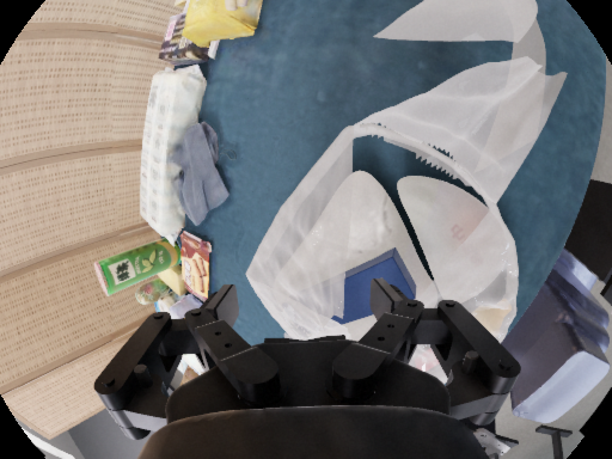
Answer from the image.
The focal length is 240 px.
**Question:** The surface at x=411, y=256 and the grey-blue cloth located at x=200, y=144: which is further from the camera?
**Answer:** grey-blue cloth located at x=200, y=144

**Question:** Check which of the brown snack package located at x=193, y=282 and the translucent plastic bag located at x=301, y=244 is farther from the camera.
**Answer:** brown snack package

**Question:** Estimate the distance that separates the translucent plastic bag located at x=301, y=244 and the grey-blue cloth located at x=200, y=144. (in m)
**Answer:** 0.268

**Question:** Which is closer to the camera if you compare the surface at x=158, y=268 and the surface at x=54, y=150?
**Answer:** surface at x=158, y=268

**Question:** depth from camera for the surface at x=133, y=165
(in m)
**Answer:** 0.957

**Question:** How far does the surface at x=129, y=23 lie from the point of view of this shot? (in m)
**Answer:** 0.470

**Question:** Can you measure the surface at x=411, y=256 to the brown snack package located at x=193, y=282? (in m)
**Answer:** 0.429

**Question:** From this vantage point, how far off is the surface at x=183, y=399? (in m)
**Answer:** 0.049

